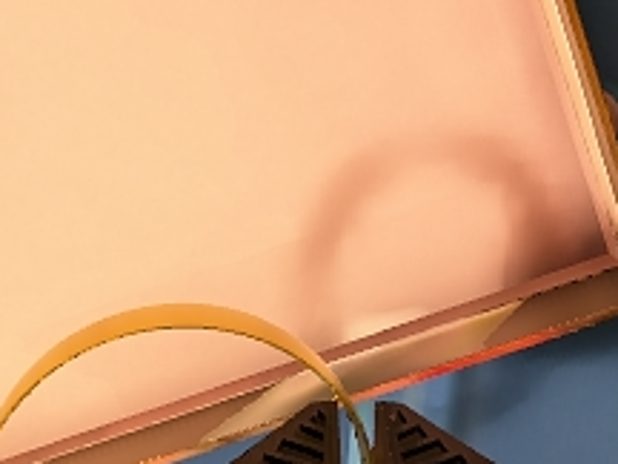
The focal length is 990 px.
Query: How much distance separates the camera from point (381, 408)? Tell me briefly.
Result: Depth: 6.0 inches.
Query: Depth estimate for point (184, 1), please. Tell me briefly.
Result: Around 8.0 inches.
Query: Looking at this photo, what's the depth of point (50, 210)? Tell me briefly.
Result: Somewhere near 8.3 inches.
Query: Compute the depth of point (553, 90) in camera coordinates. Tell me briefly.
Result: Depth: 8.0 inches.
